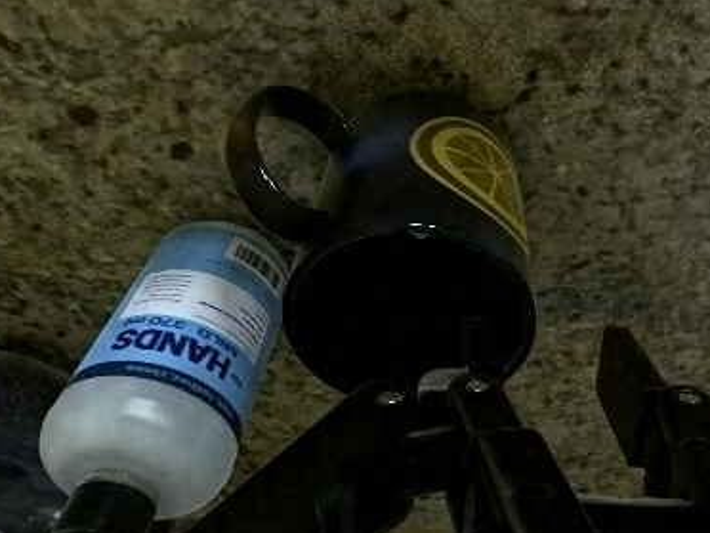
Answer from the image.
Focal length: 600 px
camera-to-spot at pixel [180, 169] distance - 286 mm
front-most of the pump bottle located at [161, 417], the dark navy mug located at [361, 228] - The dark navy mug
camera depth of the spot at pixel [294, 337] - 202 mm
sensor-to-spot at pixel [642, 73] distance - 224 mm
